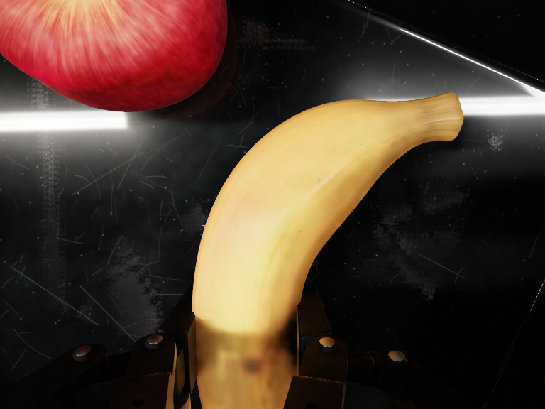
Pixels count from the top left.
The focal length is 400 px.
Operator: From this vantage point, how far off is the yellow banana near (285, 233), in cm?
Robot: about 12 cm
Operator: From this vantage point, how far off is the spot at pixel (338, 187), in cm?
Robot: about 13 cm
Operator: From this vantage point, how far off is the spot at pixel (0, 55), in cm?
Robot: about 17 cm
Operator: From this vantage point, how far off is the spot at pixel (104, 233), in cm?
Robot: about 18 cm
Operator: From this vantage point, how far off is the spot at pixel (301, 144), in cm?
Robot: about 13 cm
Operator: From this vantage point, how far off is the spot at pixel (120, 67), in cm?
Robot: about 11 cm
